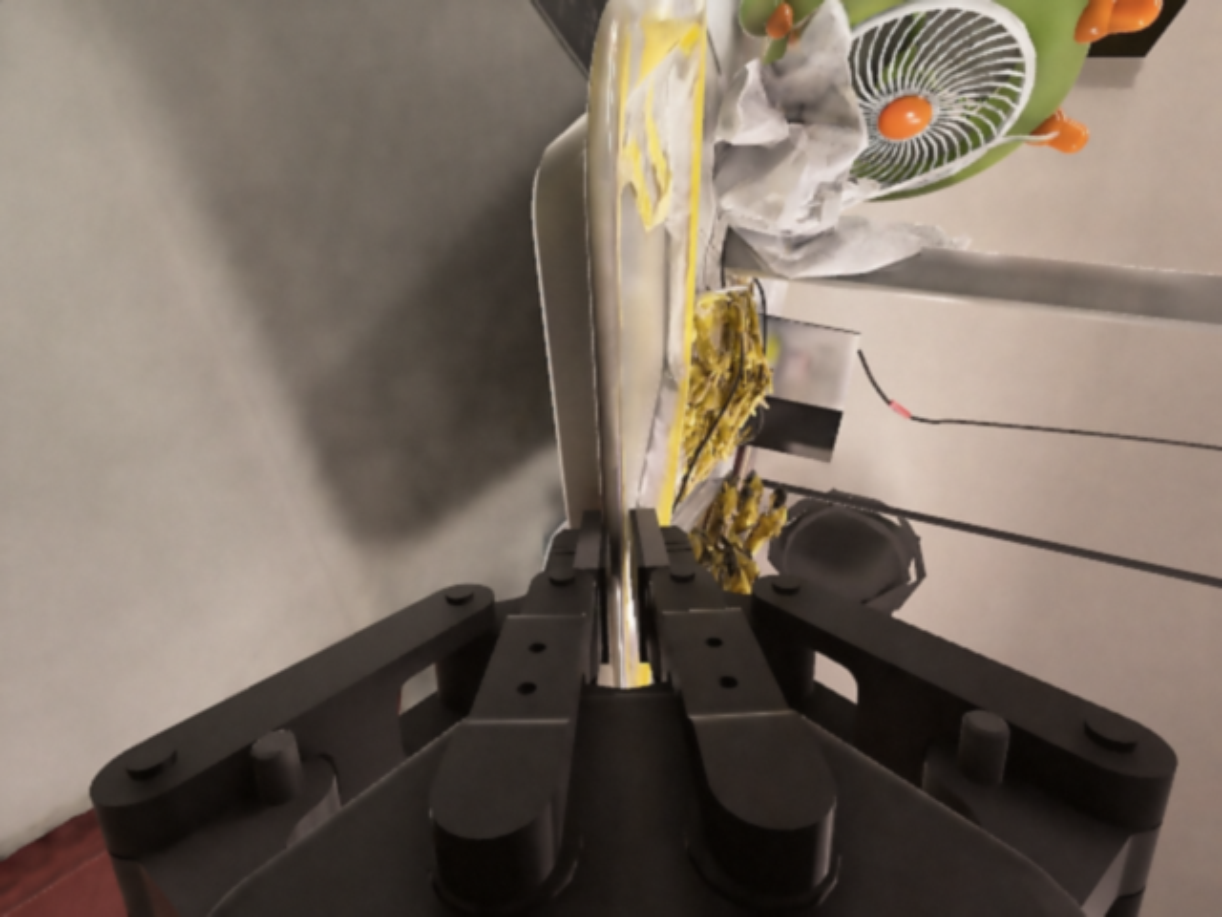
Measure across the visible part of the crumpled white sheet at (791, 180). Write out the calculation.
Physical size: about 13.5 cm
Opposite edges: (718, 219), (868, 139)
Size in the image = sqrt((868 - 718)^2 + (219 - 139)^2) = 170 px
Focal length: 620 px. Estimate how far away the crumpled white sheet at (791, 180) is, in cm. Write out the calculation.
Depth = focal length * physical size / size in the image = 620 * 13.5 / 170 = 49.2 cm
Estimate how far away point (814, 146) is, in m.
0.447
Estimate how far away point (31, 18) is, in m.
0.101
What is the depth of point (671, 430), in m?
0.429
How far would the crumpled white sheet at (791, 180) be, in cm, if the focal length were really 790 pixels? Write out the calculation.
Depth = focal length * physical size / size in the image = 790 * 13.5 / 170 = 62.7 cm
